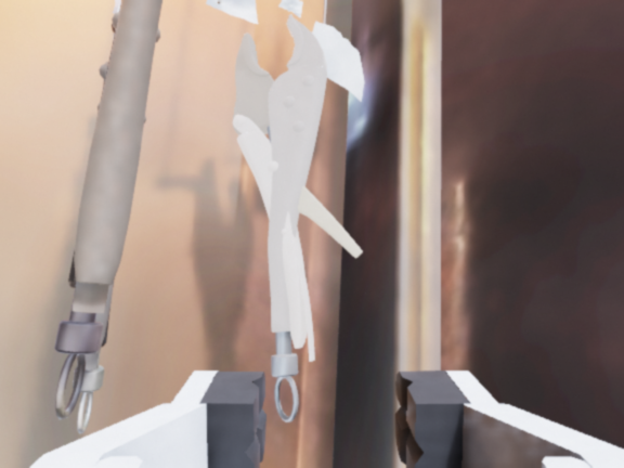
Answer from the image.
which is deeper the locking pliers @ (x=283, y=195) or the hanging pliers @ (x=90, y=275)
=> locking pliers
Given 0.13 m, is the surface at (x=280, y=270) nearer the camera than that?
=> nope
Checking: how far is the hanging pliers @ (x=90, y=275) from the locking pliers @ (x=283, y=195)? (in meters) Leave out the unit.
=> 0.131
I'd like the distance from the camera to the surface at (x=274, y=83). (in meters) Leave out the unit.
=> 0.260
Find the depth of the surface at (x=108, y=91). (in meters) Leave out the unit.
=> 0.147
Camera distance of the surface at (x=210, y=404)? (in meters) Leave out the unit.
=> 0.072
